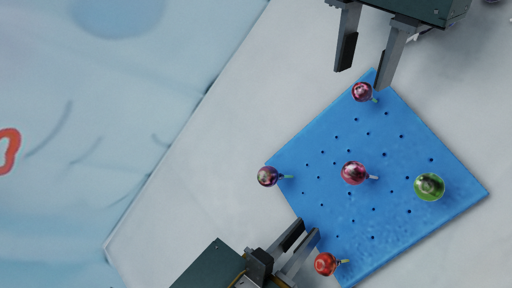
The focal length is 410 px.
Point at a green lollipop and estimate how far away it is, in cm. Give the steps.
Pixel: (431, 185)
Edges: (429, 172), (429, 201)
Size in pixels = 201 - 172 = 29 px
Actual size ~ 2.8 cm
Distance = focal length * actual size / size in pixels = 410 * 2.8 / 29 = 39.6 cm
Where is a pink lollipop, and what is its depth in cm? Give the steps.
Pixel: (357, 172)
Edges: (350, 184), (364, 166)
Size in pixels = sqrt((364 - 350)**2 + (184 - 166)**2) = 23 px
Actual size ~ 2.5 cm
Distance = focal length * actual size / size in pixels = 410 * 2.5 / 23 = 44.6 cm
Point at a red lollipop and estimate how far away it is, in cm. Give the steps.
Pixel: (323, 266)
Edges: (322, 252), (335, 269)
Size in pixels = sqrt((335 - 322)**2 + (269 - 252)**2) = 21 px
Actual size ~ 2.3 cm
Distance = focal length * actual size / size in pixels = 410 * 2.3 / 21 = 44.9 cm
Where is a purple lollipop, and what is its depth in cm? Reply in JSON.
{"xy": [272, 174], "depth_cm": 50.1}
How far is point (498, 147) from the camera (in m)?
0.44
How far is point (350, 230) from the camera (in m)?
0.50
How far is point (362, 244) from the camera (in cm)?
49.3
